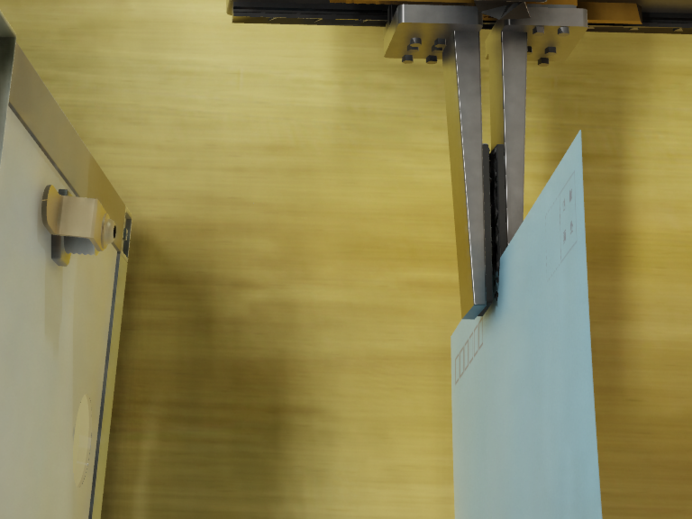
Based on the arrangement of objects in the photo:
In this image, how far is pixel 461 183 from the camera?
75.6cm

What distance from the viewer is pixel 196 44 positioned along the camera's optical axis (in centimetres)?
90.4

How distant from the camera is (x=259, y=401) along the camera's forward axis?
0.875m

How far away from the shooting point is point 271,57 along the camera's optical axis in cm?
90.1

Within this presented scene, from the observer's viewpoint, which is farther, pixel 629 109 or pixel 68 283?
pixel 629 109

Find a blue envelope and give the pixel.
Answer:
[548,398]

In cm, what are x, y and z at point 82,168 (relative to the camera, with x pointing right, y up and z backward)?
(-8.5, 2.9, -77.1)

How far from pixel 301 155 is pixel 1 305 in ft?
0.782

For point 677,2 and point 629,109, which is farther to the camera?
point 629,109

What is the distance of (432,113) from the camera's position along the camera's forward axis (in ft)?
2.929

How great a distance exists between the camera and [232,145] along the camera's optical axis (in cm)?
89.5

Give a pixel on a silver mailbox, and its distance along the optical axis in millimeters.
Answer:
[54, 269], 745 millimeters

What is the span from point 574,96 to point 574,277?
26.5cm

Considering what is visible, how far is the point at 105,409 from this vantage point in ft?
2.775

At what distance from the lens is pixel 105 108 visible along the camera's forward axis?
35.49 inches

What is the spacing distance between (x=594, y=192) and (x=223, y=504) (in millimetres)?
178

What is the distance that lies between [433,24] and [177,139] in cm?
17.1

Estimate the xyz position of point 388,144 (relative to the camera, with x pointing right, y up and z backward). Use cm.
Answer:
(1.6, 4.3, -89.1)

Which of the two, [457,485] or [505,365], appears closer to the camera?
[505,365]
